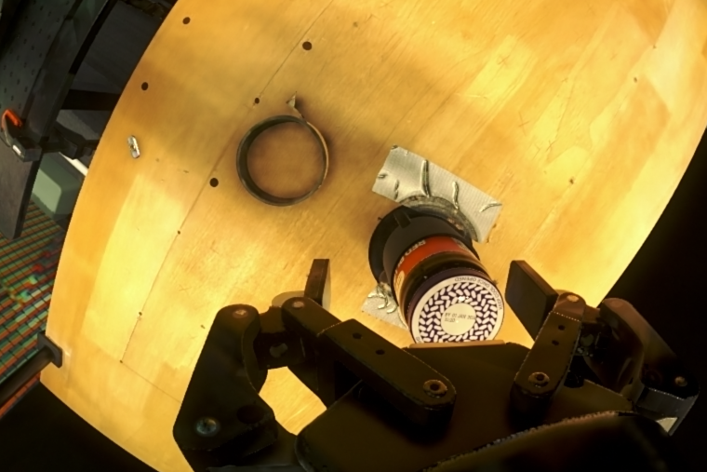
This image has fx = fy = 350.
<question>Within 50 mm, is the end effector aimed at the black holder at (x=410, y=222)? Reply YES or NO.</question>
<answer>YES.</answer>
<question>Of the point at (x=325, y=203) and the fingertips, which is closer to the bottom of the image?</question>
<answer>The fingertips.</answer>
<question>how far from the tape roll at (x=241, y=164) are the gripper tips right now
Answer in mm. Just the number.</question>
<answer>205</answer>
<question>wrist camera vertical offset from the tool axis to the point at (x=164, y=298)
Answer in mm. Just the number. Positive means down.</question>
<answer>121</answer>
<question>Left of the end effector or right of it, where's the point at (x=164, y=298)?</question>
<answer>left</answer>
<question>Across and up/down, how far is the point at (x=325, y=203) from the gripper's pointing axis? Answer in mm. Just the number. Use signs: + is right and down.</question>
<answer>(-60, 12)</answer>
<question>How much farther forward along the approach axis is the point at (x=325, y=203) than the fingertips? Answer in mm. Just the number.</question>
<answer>168</answer>
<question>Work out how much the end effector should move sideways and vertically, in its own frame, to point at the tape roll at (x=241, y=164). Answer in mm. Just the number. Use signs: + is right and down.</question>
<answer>(-134, -29)</answer>
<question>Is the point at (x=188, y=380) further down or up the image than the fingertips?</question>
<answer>Down.</answer>
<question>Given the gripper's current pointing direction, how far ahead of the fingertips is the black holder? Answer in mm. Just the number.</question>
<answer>146</answer>
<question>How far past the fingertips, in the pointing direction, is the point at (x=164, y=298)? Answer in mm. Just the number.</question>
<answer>160</answer>
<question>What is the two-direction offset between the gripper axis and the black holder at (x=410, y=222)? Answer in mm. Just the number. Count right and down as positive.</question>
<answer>(19, 23)</answer>
